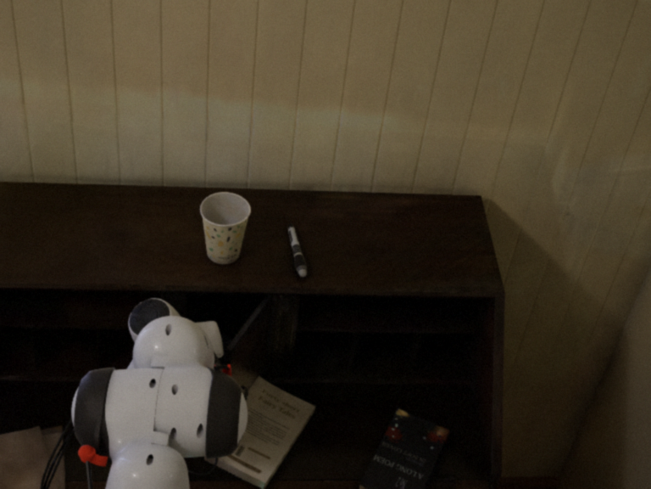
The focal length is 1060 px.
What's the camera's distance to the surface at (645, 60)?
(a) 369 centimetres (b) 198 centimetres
(b)
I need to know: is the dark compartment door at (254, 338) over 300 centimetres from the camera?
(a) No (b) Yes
(a)
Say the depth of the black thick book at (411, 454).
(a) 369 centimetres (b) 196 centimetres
(b)
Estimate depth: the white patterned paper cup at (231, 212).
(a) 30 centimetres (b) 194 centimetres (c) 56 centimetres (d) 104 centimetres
(b)
